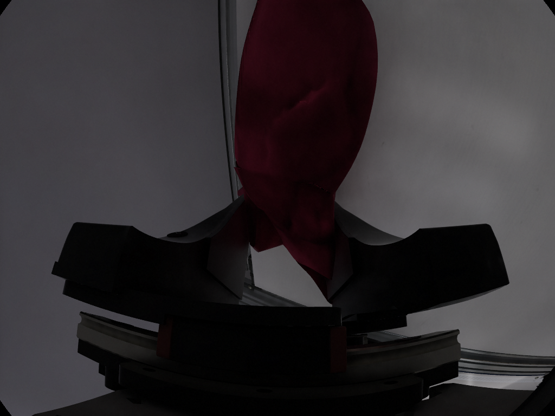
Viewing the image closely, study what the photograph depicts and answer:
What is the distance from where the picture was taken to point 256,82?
0.070 m

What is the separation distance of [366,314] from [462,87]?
0.482 feet

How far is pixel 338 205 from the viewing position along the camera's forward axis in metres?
0.118

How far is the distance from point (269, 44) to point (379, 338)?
0.396 m

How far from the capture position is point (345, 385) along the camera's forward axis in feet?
0.095

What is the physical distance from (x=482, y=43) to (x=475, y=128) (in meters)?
0.059

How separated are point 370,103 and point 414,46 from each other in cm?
10.6

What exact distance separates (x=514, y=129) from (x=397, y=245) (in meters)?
0.160

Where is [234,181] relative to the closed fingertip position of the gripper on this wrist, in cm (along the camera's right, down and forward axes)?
(-6.0, -2.6, 14.9)

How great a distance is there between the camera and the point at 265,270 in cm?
31.0

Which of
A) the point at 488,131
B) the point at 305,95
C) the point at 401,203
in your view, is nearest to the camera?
the point at 305,95

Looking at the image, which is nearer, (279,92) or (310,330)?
(310,330)

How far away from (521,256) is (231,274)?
0.258 metres

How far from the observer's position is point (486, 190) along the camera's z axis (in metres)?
0.127

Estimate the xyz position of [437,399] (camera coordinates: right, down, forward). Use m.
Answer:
(0.026, 0.031, 0.022)

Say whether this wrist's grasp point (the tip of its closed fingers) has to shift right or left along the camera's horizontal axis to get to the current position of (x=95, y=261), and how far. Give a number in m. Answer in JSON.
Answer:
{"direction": "left", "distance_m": 0.040}

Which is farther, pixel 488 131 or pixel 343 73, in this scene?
pixel 488 131

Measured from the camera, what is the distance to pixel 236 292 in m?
0.116

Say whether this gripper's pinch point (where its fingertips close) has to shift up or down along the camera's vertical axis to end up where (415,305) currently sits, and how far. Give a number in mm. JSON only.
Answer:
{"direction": "down", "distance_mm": 25}

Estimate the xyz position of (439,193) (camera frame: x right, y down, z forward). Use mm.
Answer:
(126, -11, 150)

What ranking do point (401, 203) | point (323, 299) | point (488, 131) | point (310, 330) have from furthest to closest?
point (323, 299) → point (401, 203) → point (488, 131) → point (310, 330)

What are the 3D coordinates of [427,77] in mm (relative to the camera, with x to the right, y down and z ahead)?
(96, -83, 110)

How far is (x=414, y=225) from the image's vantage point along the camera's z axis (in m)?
0.175

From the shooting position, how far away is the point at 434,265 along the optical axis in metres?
0.030

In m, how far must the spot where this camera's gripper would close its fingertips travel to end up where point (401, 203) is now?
0.099

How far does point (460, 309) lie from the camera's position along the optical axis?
0.654ft

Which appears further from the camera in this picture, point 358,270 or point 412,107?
point 412,107
